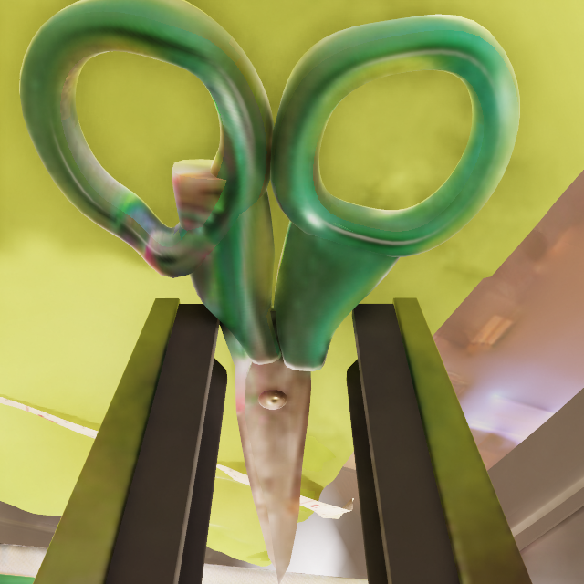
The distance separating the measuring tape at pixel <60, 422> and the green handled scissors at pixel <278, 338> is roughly 3.8 inches.
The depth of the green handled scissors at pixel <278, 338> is 3.9 inches.
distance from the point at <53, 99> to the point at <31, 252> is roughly 2.6 inches
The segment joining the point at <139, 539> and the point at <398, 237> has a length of 2.2 inches.
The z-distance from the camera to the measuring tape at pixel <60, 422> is 6.3 inches.
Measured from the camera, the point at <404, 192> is 4.7 inches away.
